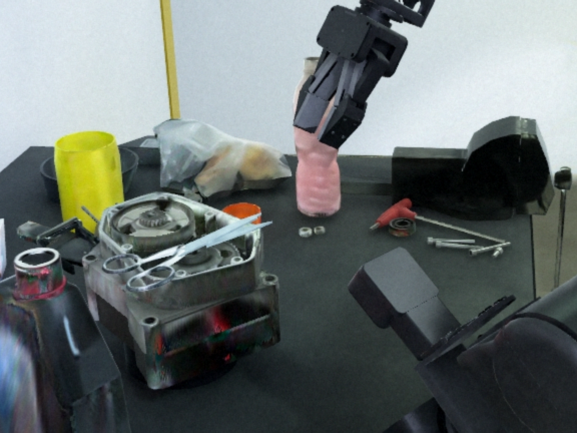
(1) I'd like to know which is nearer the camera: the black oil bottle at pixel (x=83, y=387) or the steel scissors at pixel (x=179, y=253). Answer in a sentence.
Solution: It's the black oil bottle.
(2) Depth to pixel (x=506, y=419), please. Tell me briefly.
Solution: Roughly 22.6 inches.
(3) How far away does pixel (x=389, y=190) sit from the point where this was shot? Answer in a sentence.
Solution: I'd estimate 54.5 inches.
